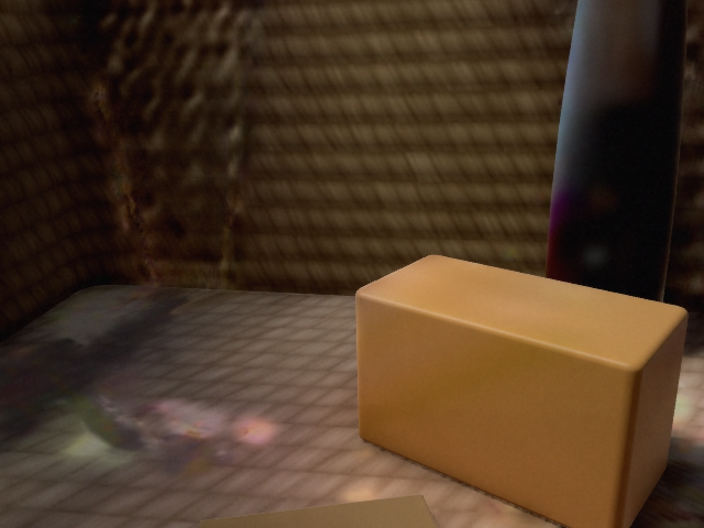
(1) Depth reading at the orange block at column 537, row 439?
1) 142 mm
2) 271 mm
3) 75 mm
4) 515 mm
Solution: 1
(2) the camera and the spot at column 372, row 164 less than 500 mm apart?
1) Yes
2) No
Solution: 1
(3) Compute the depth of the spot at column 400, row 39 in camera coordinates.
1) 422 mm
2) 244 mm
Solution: 2
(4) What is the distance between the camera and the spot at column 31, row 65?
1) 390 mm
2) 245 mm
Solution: 2
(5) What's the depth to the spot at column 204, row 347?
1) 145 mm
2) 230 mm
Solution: 2
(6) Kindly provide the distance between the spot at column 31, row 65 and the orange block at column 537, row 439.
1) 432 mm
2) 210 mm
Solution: 2
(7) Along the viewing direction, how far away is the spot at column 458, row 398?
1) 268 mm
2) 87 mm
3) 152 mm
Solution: 3
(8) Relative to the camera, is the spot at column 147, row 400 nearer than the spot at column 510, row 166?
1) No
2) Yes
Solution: 2
